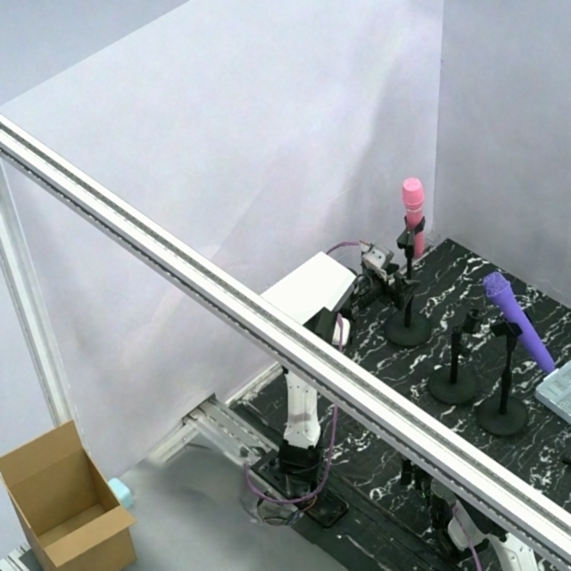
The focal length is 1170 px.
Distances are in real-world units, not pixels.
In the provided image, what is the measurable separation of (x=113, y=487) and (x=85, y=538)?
0.917ft

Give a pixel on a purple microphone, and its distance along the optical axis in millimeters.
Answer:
(501, 286), 2261 millimeters

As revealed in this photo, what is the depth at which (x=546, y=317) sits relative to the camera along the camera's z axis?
272.7cm

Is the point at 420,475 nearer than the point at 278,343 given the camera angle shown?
No

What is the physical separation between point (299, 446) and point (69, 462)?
45.2 cm

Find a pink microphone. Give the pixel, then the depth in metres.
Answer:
(413, 202), 2.437 metres

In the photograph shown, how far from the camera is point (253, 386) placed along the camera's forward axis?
2.685 meters

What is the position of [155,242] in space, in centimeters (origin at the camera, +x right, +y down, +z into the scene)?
(-17.1, -5.7, 154.6)

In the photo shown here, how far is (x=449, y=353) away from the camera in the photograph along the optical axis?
8.747 ft

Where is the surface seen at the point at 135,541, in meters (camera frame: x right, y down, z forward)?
(-0.304, 0.517, 2.373)

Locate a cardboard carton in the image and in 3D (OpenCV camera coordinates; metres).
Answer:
[78, 530], at (-0.379, 0.450, 2.157)

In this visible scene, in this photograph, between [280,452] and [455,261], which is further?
[455,261]

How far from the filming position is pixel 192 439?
2542 mm

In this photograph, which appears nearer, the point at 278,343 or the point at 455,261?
the point at 278,343

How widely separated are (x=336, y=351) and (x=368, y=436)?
3.837 feet

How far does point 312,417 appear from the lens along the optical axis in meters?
2.287

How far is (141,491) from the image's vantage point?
8.058 feet

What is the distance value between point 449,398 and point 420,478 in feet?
0.979

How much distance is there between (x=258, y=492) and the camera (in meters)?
2.355

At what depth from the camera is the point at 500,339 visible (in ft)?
8.816
